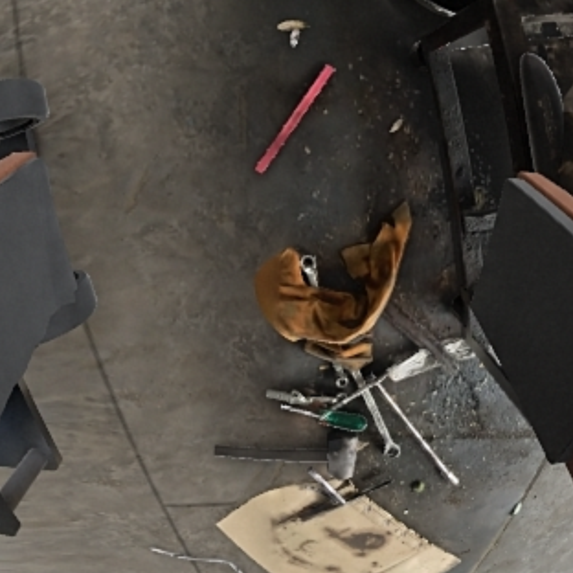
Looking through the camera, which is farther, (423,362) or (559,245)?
(423,362)

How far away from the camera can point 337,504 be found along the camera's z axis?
73.3 cm

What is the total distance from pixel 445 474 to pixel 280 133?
63.6 centimetres

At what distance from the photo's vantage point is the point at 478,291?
2.85 inches

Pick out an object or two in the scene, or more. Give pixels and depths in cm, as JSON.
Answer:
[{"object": "beige sheet", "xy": [320, 562], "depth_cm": 80.5}, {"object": "orange rag", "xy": [335, 325], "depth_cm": 59.2}, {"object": "black metal engine stand", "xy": [507, 48], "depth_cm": 27.3}]

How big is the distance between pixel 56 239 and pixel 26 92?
0.464 meters

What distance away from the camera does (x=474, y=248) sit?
1.671 feet

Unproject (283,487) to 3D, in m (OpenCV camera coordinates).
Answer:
(-0.002, 0.359, 0.731)

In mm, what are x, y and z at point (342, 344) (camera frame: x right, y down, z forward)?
(79, 83, 620)

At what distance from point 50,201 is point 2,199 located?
0.014 m

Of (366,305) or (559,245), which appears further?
(366,305)

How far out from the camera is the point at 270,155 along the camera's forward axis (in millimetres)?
533

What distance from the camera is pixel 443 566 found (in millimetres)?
833

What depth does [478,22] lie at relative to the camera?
0.295 meters

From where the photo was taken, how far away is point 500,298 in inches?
2.54

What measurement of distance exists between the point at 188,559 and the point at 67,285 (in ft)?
3.190

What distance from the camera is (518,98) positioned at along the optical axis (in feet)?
0.939

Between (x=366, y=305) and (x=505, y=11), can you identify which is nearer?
(x=505, y=11)
